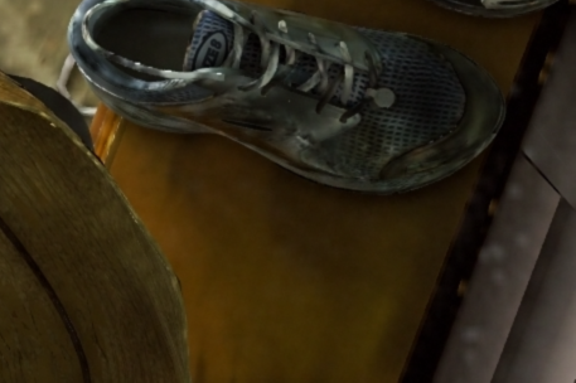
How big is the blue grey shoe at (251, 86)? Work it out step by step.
True size ≈ 25.6 cm
Endpoints: (70, 51), (495, 135)
Size in the image = √((495 − 70)² + (135 − 51)²) = 433 px
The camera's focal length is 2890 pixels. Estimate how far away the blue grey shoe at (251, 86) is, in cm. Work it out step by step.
Depth = focal length × true size ÷ size in the image = 2890 × 25.6 ÷ 433 = 170.9 cm
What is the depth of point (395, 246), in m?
1.758
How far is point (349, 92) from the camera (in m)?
1.710
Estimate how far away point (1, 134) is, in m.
1.391
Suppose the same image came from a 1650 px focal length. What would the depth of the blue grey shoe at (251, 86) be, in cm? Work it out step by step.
Depth = focal length × true size ÷ size in the image = 1650 × 25.6 ÷ 433 = 97.6 cm
